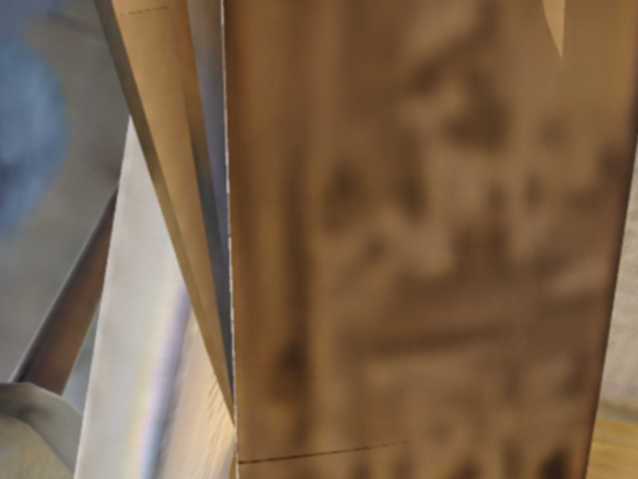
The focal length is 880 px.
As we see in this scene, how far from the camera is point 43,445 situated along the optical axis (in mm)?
521

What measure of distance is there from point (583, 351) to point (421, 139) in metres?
0.028

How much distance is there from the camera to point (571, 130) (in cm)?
7.5

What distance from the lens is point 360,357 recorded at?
0.079 metres

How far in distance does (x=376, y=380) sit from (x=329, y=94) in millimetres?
27

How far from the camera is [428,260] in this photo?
0.251ft

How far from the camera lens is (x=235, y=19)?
0.216 ft

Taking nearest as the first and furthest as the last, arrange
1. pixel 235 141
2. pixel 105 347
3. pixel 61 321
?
1. pixel 235 141
2. pixel 105 347
3. pixel 61 321

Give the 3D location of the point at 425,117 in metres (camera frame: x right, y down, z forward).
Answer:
(0.009, -0.010, 0.071)

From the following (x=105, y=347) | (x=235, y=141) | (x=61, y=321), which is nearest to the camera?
(x=235, y=141)

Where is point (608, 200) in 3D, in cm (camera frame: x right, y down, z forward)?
(2.6, -0.3, 7.8)

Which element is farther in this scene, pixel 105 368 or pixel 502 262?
pixel 105 368

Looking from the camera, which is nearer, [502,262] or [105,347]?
[502,262]

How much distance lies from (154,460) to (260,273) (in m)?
0.210

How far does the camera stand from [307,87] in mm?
69

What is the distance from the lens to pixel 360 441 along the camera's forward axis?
82 millimetres

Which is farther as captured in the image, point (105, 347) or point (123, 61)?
point (105, 347)

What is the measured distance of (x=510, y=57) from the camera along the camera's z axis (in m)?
0.071

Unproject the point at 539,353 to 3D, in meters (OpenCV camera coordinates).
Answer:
(0.021, 0.011, 0.083)

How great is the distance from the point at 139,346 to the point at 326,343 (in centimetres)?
18.0

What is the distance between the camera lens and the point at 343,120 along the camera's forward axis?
0.070m

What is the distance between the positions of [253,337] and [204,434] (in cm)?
28.6

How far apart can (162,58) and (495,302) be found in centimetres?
3.7
